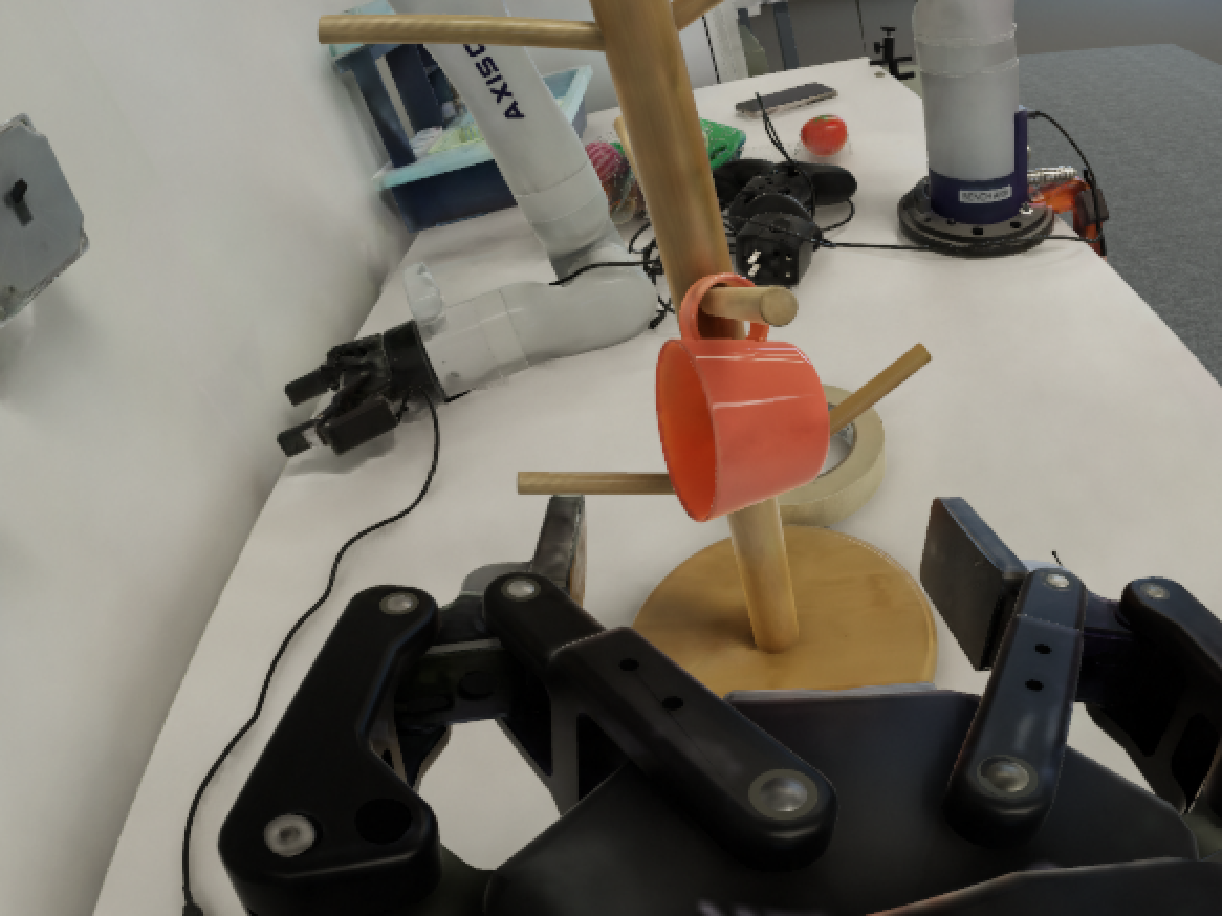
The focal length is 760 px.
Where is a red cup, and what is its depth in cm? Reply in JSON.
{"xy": [722, 447], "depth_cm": 21.2}
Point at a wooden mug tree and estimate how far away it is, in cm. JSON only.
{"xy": [634, 15], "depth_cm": 19.4}
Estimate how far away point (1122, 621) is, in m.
0.107
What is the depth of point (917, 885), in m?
0.061
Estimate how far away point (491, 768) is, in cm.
36.4
